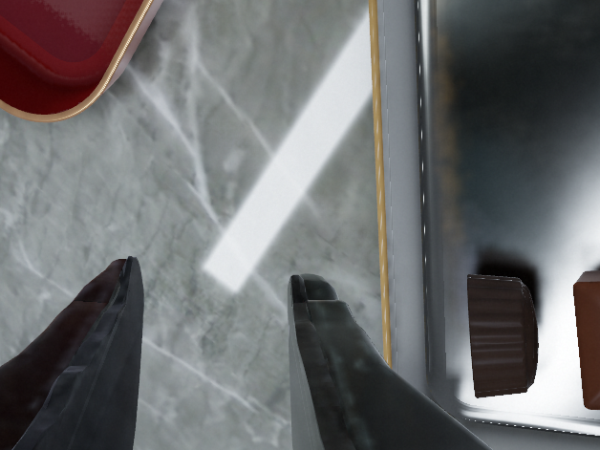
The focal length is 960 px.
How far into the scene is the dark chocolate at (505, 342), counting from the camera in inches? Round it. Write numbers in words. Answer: ten inches
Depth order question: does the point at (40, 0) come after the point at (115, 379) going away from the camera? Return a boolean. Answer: true
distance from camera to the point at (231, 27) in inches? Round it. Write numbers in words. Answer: eleven inches
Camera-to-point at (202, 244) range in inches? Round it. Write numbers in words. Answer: twelve inches
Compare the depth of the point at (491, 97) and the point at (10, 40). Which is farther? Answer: the point at (10, 40)
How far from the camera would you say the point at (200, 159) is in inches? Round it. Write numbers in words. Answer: twelve inches
